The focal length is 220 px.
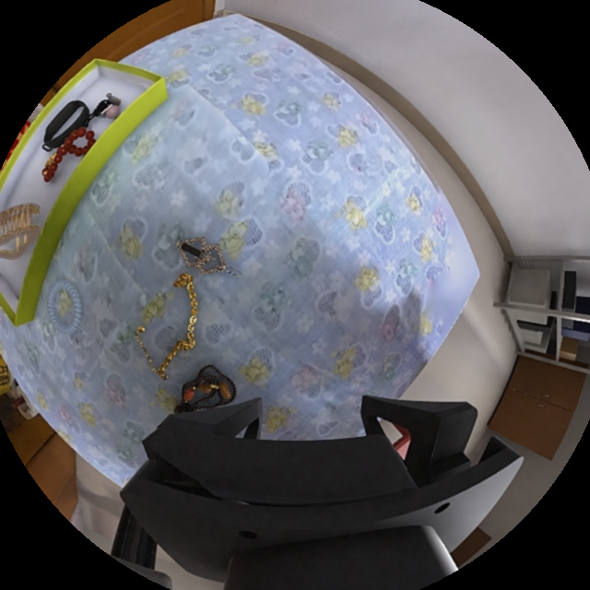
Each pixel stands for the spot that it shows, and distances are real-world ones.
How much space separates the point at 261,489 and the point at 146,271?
0.592 ft

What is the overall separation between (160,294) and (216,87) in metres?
0.225

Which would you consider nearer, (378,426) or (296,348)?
(378,426)

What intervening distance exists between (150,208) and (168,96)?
0.453ft

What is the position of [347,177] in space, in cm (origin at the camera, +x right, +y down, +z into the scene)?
(5.3, -11.9, 19.7)

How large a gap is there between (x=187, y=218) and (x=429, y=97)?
120.4cm

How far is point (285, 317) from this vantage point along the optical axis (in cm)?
19.2

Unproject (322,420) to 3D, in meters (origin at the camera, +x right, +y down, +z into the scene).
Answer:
(0.030, 0.137, 0.212)

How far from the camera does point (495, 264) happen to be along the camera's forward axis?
107.8 centimetres

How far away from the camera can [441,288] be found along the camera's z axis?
0.245 m

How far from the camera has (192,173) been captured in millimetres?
159

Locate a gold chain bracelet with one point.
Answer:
[190, 327]

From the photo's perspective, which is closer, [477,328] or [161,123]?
[161,123]

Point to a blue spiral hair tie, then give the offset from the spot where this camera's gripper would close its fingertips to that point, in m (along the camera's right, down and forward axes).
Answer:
(54, 289), offset (-0.239, -0.075, -0.007)

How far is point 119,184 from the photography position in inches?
5.48

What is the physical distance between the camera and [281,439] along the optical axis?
0.201m

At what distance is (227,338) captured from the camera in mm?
179

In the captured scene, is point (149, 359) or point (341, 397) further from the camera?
point (341, 397)

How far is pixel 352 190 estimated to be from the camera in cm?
20.0

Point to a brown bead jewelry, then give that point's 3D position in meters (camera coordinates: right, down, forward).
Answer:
(188, 392), at (-0.092, 0.084, 0.162)
